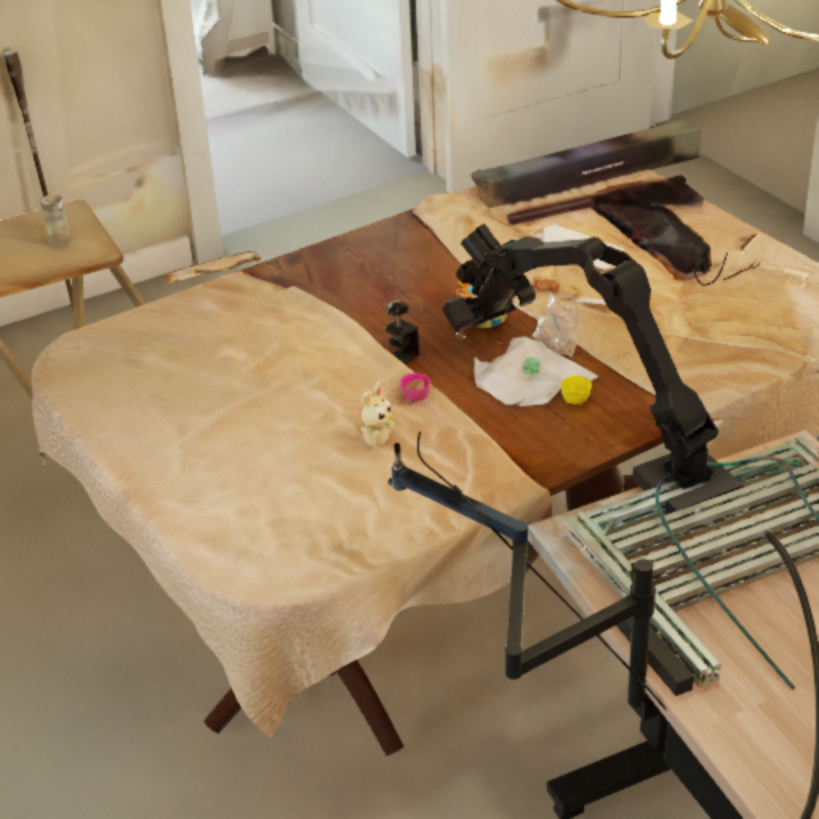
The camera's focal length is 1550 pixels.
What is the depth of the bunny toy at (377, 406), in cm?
297.5
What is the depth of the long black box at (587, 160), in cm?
361.7
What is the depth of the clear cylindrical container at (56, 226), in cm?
356.5
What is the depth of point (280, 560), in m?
2.623
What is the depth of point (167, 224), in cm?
480.5
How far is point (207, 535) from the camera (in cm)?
268.9
